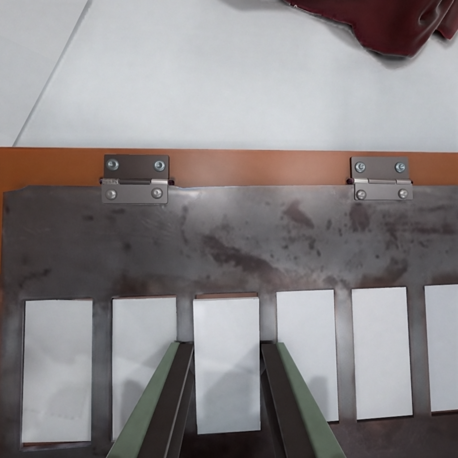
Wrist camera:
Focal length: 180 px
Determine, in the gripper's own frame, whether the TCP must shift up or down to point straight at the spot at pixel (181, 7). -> Up.
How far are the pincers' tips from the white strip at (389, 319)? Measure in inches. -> About 3.9in.
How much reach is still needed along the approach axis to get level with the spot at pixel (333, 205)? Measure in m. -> About 0.021m.
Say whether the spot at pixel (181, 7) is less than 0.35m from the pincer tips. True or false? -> True.
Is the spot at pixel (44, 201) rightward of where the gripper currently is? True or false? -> False.
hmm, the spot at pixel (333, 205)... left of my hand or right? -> Right.
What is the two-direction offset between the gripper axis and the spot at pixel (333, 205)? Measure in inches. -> 2.5in right / 3.3in up.
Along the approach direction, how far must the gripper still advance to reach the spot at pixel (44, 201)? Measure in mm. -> About 12mm.
